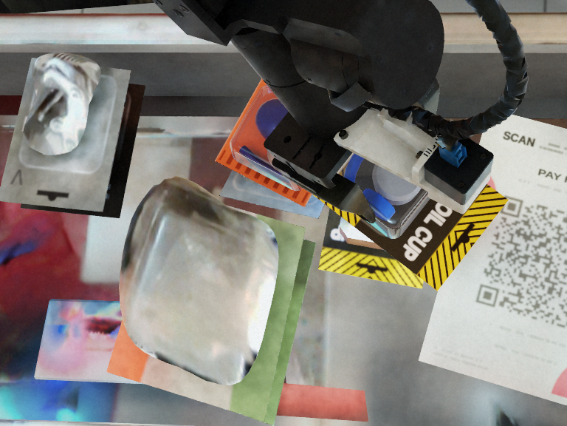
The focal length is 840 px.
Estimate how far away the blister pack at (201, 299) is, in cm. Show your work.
Real span: about 15.0 cm
Edges: (181, 395), (222, 202)
Apparent span = sqrt((222 - 181)^2 + (395 - 202)^2) = 197 px
Depth = focal length * real span / apparent span = 840 * 15.0 / 197 = 64.0 cm
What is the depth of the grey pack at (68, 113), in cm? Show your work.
Real span: about 12.4 cm
Edges: (50, 206), (80, 55)
Apparent span = sqrt((80 - 50)^2 + (206 - 55)^2) = 154 px
Depth = focal length * real span / apparent span = 840 * 12.4 / 154 = 67.6 cm
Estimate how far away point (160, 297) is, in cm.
60.3
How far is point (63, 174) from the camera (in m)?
0.683
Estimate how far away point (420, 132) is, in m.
0.489
